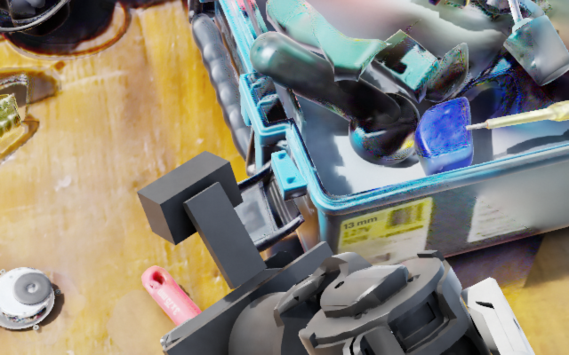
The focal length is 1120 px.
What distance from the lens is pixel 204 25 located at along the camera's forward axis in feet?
2.605

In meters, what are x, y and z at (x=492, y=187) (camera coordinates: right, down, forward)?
(0.121, 0.006, 0.654)

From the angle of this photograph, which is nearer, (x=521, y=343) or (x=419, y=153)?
(x=521, y=343)

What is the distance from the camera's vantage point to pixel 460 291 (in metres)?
0.436

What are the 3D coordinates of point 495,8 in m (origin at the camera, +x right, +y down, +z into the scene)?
(0.141, -0.113, 0.748)

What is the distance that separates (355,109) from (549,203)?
0.436 ft

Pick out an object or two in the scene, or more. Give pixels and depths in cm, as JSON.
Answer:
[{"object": "round disc", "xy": [20, 294], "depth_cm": 66.7}, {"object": "black round tool handle", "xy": [305, 76], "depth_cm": 67.6}, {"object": "blue rounded block", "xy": [448, 141], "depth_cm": 67.7}, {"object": "yellow screwdriver", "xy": [555, 111], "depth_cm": 69.9}, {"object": "red screwdriver", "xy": [160, 277], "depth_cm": 67.3}]

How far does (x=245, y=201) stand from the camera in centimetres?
67.3

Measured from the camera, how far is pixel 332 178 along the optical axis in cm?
68.9

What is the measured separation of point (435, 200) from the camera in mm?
646

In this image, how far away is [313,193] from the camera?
0.625m

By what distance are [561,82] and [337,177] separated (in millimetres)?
173

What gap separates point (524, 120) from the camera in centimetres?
69.4

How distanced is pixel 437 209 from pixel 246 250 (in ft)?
0.520

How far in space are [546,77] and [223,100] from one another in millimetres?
213

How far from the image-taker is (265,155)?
2.181 ft

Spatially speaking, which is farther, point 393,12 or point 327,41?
point 393,12

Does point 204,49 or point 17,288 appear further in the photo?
point 204,49
